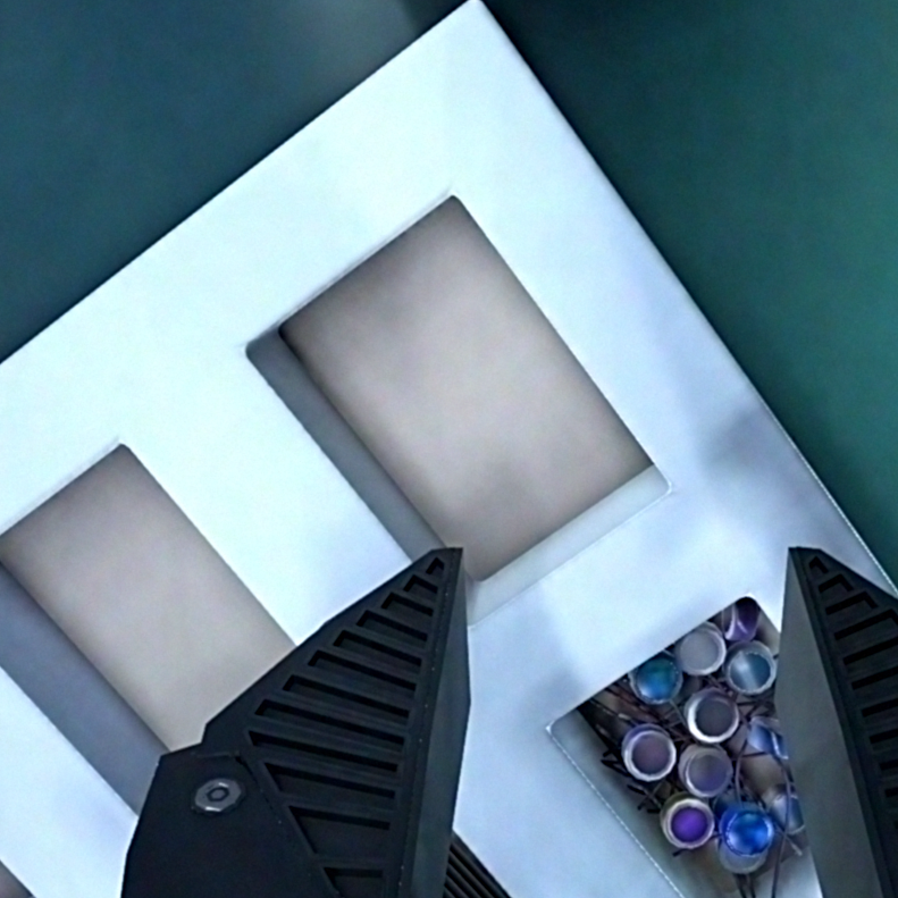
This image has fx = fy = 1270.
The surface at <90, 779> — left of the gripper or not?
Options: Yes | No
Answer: Yes
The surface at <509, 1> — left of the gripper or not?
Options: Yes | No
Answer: Yes
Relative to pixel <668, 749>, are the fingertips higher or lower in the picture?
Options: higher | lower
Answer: higher
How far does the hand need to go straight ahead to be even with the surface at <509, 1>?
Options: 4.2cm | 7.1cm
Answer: 7.1cm
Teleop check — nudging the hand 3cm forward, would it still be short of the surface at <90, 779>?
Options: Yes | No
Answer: No
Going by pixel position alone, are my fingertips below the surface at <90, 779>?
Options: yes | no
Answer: no
